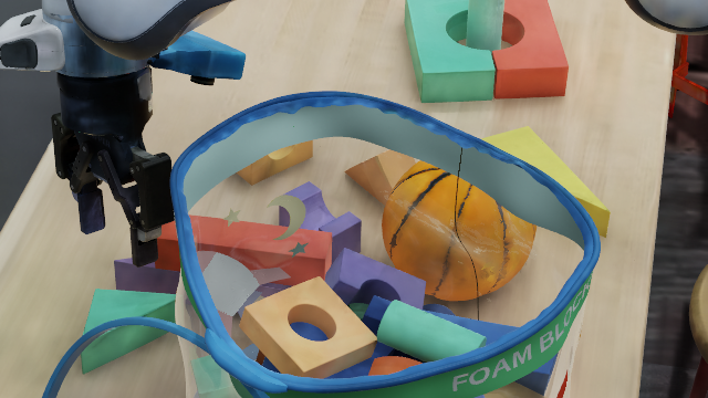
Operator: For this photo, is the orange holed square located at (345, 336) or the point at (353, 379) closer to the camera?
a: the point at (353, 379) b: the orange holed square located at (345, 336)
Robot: a
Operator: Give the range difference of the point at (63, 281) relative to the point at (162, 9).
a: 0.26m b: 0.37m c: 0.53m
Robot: b
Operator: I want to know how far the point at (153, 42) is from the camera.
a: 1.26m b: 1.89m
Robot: a
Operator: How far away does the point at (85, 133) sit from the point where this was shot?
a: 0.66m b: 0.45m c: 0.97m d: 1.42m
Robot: d
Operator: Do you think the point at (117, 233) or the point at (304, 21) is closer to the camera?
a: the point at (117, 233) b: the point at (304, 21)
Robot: a
